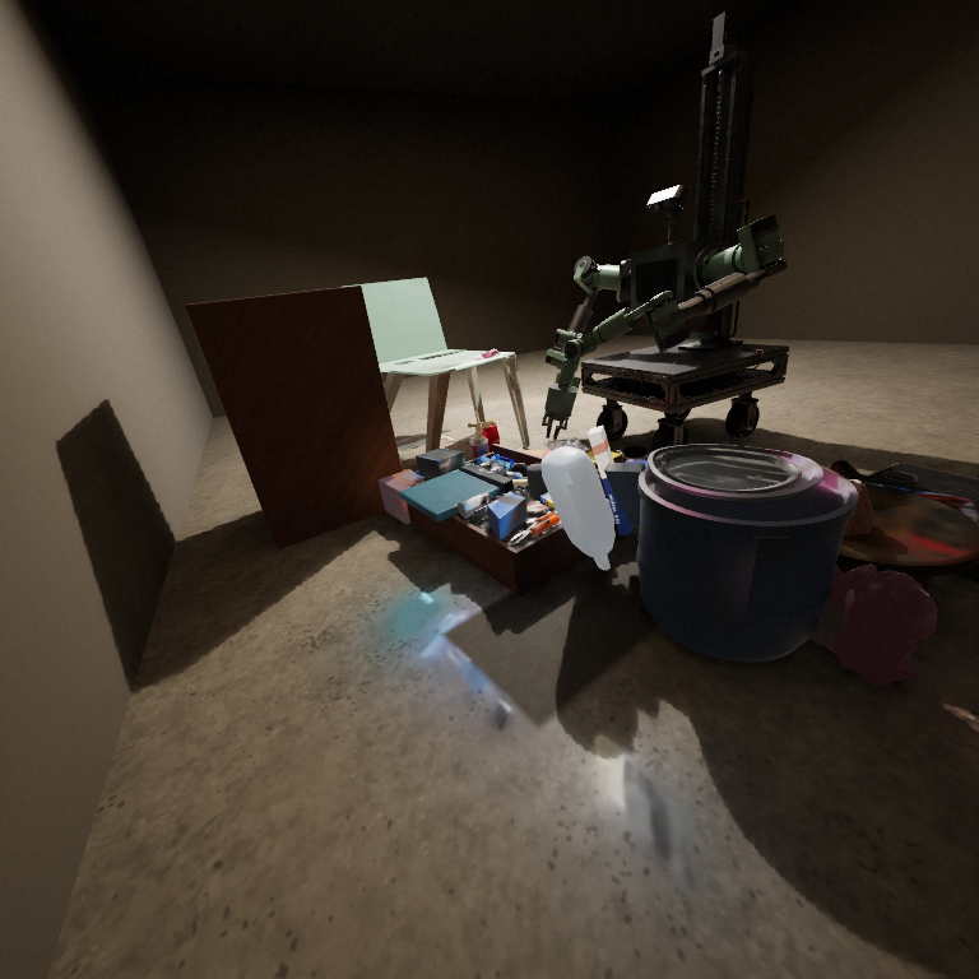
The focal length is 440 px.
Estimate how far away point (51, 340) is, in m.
1.142
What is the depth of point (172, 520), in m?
1.661
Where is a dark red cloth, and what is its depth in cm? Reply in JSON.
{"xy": [868, 602], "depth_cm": 71.9}
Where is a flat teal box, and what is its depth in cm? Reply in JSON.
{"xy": [449, 490], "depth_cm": 134.8}
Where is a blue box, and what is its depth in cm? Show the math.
Location: (501, 515)
Opposite edges: (489, 526), (524, 497)
Apparent size = sqrt((524 - 489)^2 + (526 - 497)^2) = 45 px
Physical size: about 11.9 cm
Distance from the camera = focal length * physical size / apparent size = 440 * 11.9 / 45 = 116.4 cm
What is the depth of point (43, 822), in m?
0.611
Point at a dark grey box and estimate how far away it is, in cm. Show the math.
Location: (428, 463)
Opposite edges: (418, 468), (463, 456)
Apparent size = sqrt((463 - 418)^2 + (468 - 456)^2) = 47 px
Physical size: about 16.8 cm
Distance from the camera = focal length * physical size / apparent size = 440 * 16.8 / 47 = 157.3 cm
